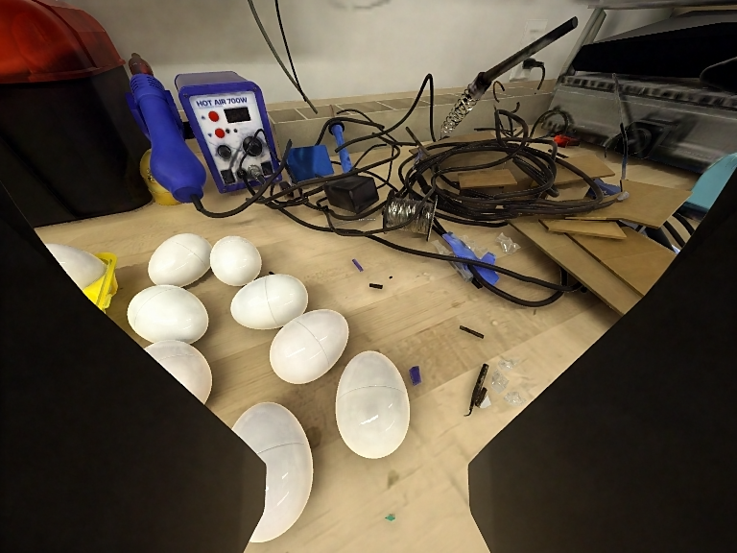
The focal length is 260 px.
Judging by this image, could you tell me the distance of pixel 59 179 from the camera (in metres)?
0.31

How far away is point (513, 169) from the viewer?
0.43 metres

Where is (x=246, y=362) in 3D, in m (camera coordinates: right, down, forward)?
(-0.097, 0.068, 0.202)

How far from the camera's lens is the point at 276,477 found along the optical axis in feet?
0.38

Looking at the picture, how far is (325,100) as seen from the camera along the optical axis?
0.58 m

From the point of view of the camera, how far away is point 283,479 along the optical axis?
0.384 feet

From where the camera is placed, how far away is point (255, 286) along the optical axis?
201 mm

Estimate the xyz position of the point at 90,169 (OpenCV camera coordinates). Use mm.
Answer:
(-347, -134, 319)

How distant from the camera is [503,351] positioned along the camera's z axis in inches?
8.22

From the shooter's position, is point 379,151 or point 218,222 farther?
point 379,151

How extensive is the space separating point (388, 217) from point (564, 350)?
0.21m

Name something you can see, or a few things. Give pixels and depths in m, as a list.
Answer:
- soldering iron (508, 61): 0.366 m
- white egg (181, 319): 0.190 m
- blue hot air gun (178, 162): 0.301 m
- cardboard sheet (636, 265): 0.232 m

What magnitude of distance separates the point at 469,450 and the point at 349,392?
0.09 meters

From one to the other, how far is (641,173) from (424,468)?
639 mm

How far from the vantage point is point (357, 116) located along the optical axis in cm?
50.1

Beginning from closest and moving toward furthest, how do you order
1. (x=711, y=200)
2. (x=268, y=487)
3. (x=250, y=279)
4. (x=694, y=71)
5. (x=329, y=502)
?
(x=268, y=487) < (x=329, y=502) < (x=250, y=279) < (x=711, y=200) < (x=694, y=71)

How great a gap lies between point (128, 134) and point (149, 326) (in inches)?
13.40

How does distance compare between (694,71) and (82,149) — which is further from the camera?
(694,71)
